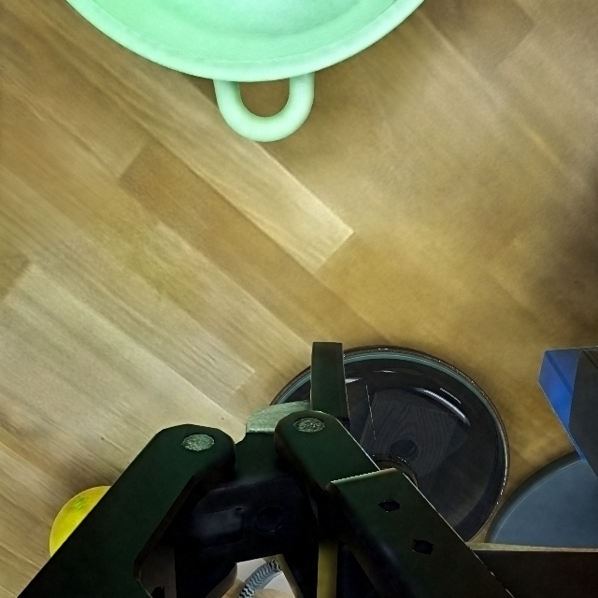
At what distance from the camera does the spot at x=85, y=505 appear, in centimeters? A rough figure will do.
34
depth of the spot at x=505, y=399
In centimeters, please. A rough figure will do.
34
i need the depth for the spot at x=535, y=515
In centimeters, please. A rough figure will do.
36
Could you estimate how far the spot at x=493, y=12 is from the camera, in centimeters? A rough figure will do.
28
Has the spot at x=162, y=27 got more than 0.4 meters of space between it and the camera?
no
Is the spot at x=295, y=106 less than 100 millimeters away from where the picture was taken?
no
